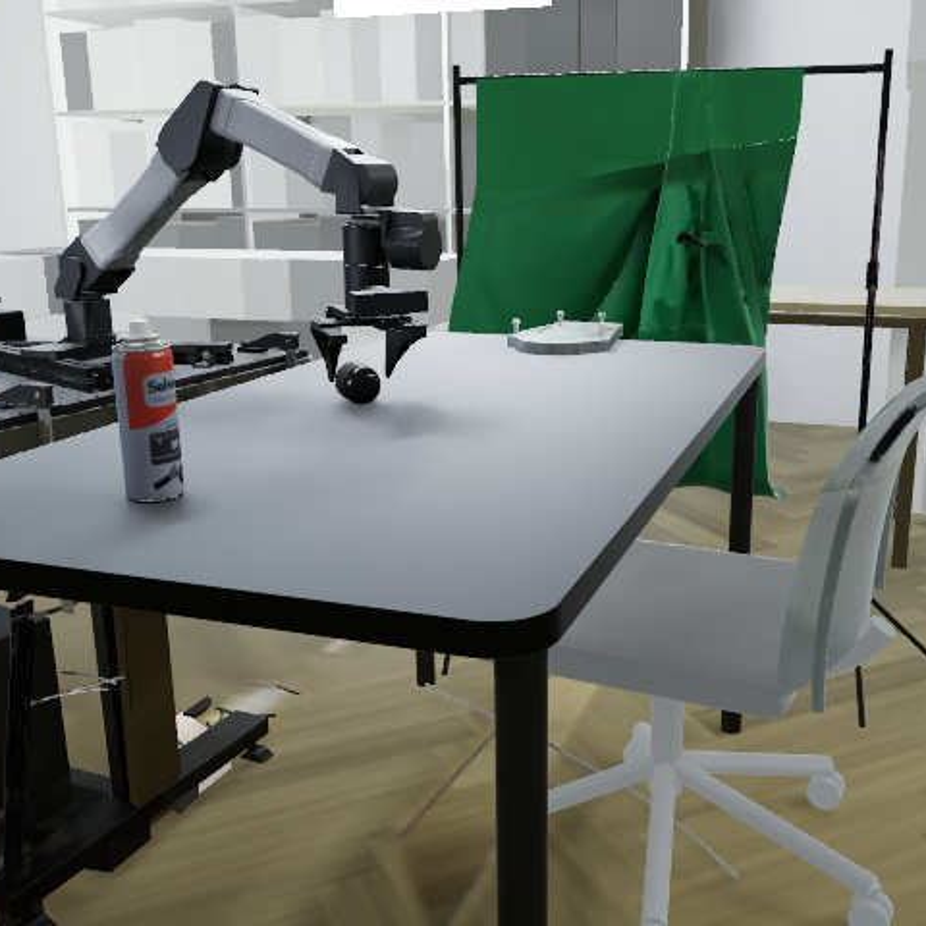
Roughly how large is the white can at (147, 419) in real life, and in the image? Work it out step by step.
Physical span ≈ 16.7 cm
Edge pixels: (138, 320), (155, 503)
Span in the image = √((155 − 138)² + (503 − 320)²) = 184 px
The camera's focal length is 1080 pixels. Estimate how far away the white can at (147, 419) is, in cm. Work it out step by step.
Distance = focal length × physical span / span in the image = 1080 × 16.7 / 184 = 98.0 cm
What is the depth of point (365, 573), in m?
0.816
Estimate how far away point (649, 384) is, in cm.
155.2
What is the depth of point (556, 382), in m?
1.570
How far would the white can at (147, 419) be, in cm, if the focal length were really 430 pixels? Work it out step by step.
Distance = focal length × physical span / span in the image = 430 × 16.7 / 184 = 39.0 cm
